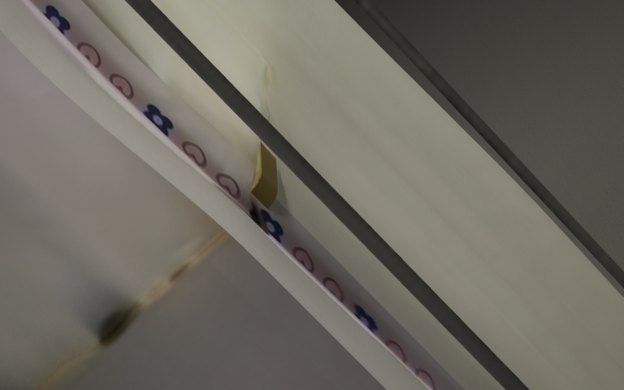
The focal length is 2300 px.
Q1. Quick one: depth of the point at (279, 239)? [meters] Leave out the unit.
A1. 2.18

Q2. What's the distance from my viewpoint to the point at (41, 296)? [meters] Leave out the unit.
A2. 2.20

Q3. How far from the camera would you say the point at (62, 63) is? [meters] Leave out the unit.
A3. 2.07

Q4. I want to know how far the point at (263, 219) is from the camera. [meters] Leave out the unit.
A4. 2.18

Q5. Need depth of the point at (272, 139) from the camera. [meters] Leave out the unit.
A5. 1.99

